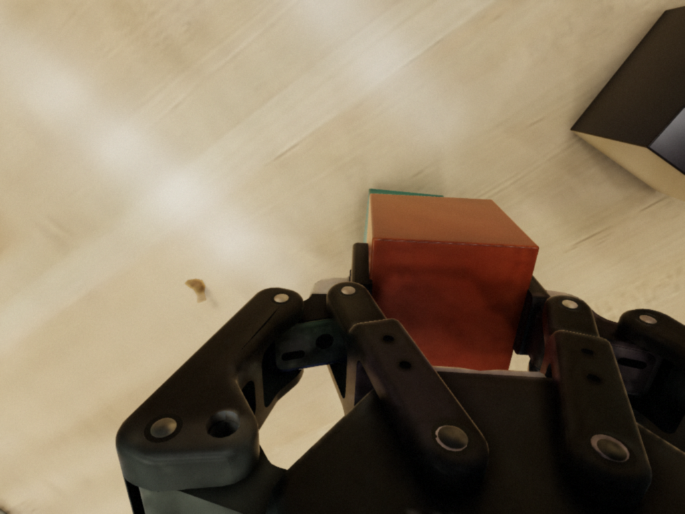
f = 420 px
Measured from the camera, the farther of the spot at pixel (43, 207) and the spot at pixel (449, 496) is the spot at pixel (43, 207).
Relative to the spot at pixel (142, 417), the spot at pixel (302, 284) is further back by 0.200 metres.
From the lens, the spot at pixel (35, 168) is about 0.252 metres away.
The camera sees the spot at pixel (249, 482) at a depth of 0.073 metres.
